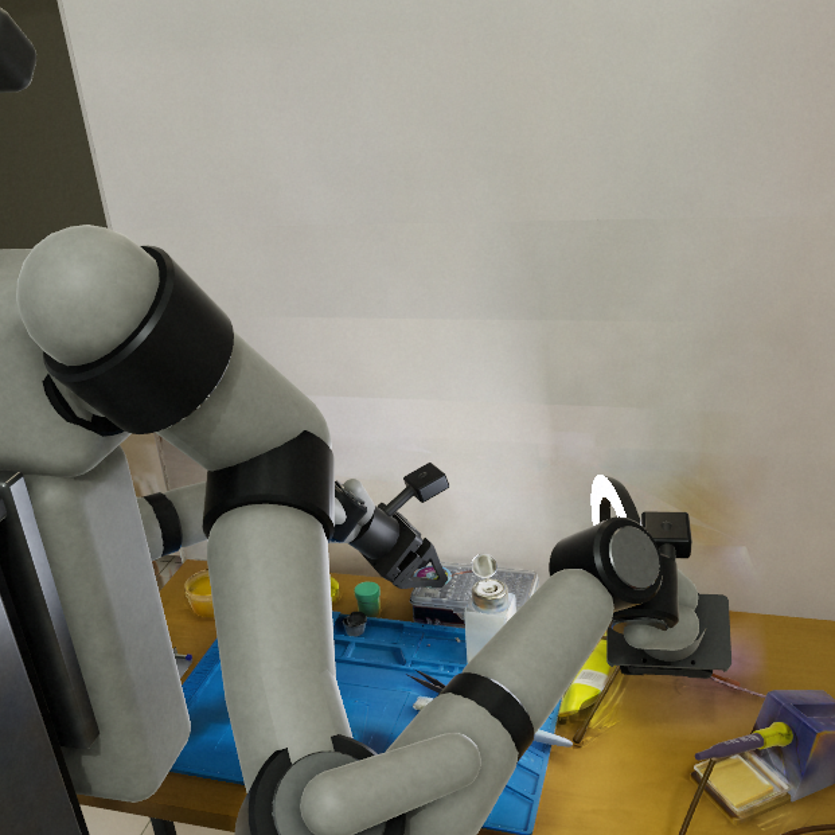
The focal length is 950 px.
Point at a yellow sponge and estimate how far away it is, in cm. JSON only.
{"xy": [744, 785], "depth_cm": 95.2}
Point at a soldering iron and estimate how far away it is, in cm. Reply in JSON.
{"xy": [768, 737], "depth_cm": 92.9}
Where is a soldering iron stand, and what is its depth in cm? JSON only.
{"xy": [812, 714], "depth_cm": 98.1}
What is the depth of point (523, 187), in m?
1.06
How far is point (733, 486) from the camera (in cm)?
115.6
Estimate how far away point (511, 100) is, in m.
1.02
